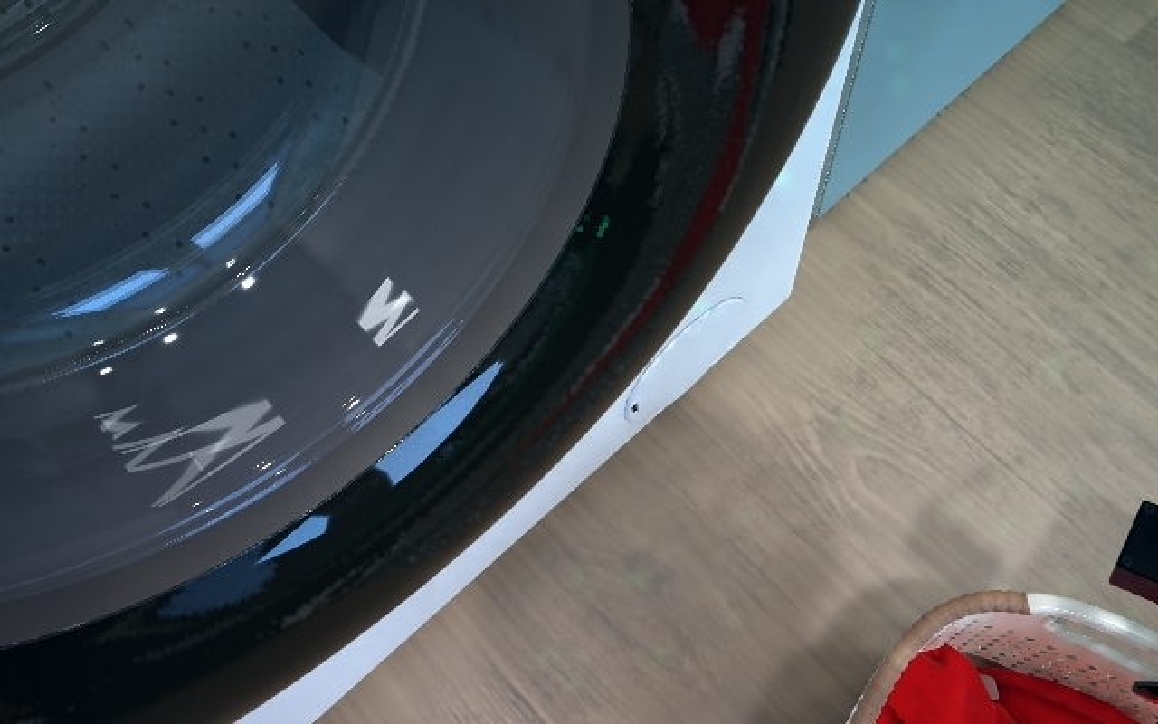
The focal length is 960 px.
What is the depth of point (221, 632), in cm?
37.0
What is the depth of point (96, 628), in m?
0.331
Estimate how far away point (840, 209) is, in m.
0.763
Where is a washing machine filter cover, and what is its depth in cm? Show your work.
Position in the image: (701, 350)
Endpoints: (627, 418), (743, 302)
Size in the image = sqrt((743 - 627)^2 + (418 - 302)^2) = 164 px
Real size: about 10.8 cm
Depth = focal length * real size / size in the image = 960 * 10.8 / 164 = 63.2 cm
